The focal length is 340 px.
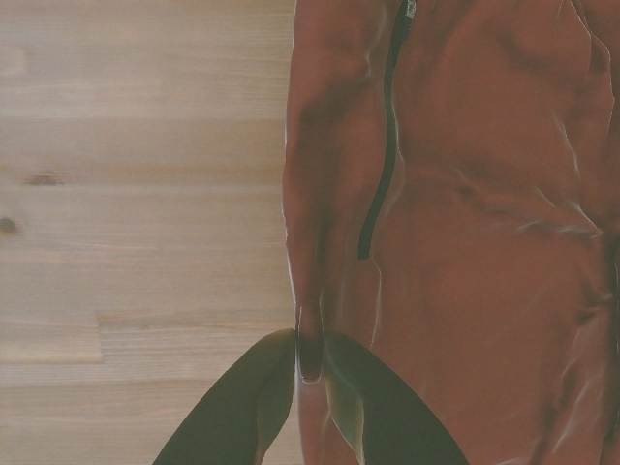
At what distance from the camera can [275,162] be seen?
0.788ft

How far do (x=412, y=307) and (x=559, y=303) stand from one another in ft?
0.39

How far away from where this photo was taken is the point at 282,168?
0.791 feet

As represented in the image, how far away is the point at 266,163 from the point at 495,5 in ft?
0.53

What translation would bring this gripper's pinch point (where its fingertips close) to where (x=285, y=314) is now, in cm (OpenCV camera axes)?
(-1.9, 1.7, 11.8)

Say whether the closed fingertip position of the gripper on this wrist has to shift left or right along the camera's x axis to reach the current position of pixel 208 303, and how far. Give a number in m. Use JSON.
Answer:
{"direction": "left", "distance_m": 0.078}

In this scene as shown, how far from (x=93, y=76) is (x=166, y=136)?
0.06m

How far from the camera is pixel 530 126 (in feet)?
0.71

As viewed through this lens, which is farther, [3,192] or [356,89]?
[3,192]

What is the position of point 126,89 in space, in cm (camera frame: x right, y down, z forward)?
(-12.5, -9.7, 23.2)

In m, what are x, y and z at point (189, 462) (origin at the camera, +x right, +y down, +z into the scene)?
(-0.023, 0.043, 0.064)

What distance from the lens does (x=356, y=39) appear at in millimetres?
150

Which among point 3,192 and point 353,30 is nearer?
point 353,30

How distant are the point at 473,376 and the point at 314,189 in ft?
0.62

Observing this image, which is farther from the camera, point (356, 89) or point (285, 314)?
point (285, 314)

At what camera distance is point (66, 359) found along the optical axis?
0.881 feet

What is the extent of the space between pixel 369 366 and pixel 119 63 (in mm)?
247

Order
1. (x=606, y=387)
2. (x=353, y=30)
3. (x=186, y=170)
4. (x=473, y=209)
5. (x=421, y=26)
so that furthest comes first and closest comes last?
(x=606, y=387)
(x=186, y=170)
(x=473, y=209)
(x=421, y=26)
(x=353, y=30)

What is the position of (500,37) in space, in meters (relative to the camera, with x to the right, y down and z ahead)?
(0.110, -0.113, 0.196)

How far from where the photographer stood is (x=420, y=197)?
20.9cm

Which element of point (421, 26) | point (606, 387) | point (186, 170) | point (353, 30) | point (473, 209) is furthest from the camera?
point (606, 387)

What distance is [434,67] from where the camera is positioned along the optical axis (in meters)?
0.19

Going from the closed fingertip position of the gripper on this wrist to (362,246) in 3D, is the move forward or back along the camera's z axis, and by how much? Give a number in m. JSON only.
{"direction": "forward", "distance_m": 0.041}

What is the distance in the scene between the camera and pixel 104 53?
228 mm

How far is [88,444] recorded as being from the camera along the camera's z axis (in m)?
0.28

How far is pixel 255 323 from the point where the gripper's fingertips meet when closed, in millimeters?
129

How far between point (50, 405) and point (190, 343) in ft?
0.42
